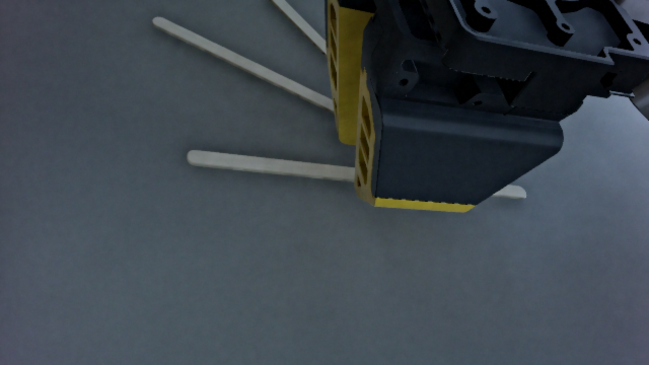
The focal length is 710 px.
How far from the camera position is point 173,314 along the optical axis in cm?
20.3

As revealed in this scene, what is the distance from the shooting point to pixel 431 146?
0.196 m

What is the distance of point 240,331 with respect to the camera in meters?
0.207

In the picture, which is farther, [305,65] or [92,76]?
[305,65]

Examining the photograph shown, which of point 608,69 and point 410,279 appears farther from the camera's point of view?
point 410,279

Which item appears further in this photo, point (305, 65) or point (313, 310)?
point (305, 65)

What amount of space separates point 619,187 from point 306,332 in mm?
183

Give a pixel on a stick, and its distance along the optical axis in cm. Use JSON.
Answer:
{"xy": [203, 156], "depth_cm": 24.2}

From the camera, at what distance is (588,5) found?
7.46 inches

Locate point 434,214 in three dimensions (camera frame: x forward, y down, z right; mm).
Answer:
(269, 12, 41)

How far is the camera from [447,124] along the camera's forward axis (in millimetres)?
192

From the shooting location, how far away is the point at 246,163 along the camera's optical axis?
0.247 meters

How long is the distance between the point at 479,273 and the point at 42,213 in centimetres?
14.8

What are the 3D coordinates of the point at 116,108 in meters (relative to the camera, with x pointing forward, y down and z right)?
(0.245, -0.025, -0.071)

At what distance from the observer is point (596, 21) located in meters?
0.186

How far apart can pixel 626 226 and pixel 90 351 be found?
0.227m

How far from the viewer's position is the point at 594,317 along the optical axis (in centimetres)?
26.4

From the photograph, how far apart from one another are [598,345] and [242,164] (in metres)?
0.142
